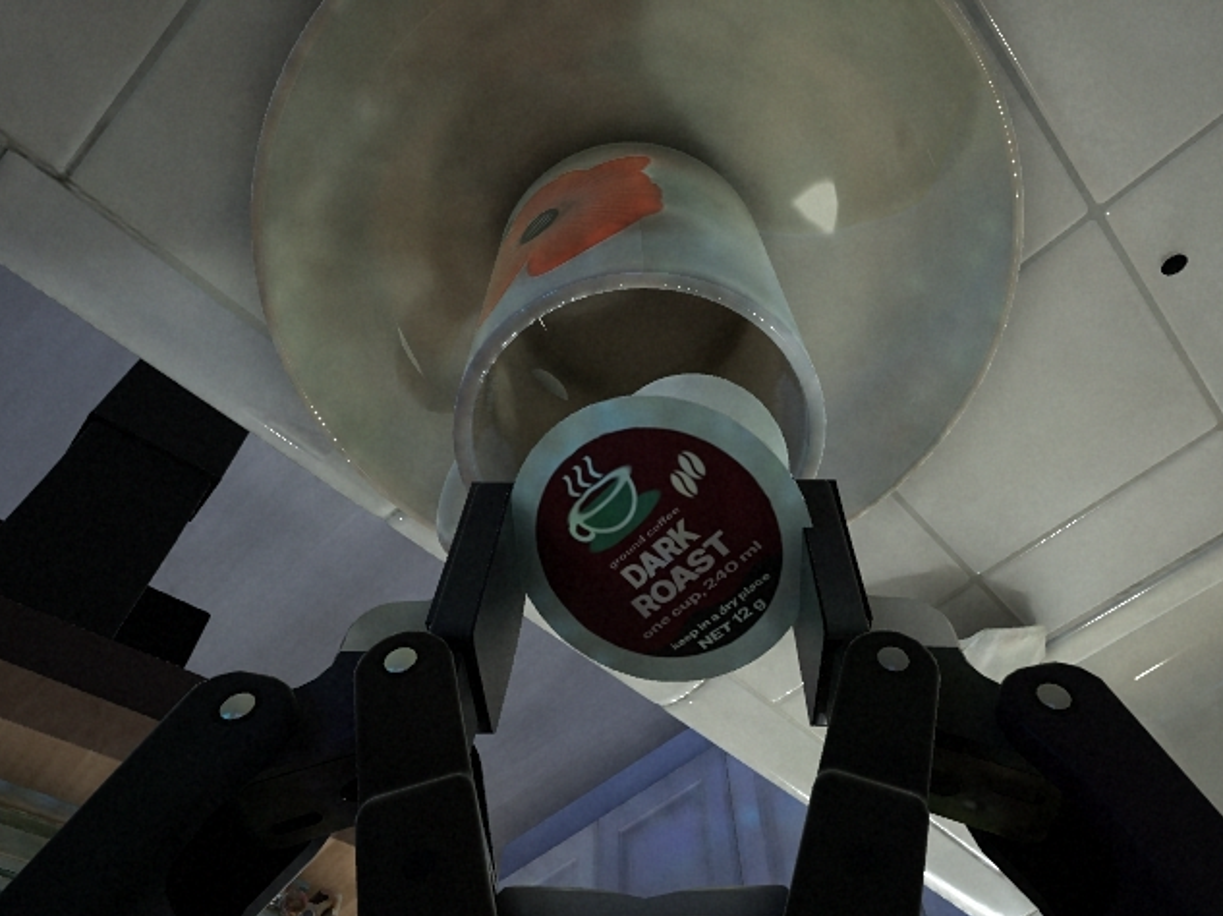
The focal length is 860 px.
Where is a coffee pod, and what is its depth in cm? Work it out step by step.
Pixel: (698, 495)
Edge pixels: (521, 583), (799, 490)
Size in pixels = sqrt((799 - 521)^2 + (583 - 490)^2) = 293 px
Actual size ≈ 5.0 cm
Depth = focal length * actual size / size in pixels = 860 * 5.0 / 293 = 14.7 cm
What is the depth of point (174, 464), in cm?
71.0
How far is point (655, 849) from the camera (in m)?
1.633
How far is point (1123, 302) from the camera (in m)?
0.299
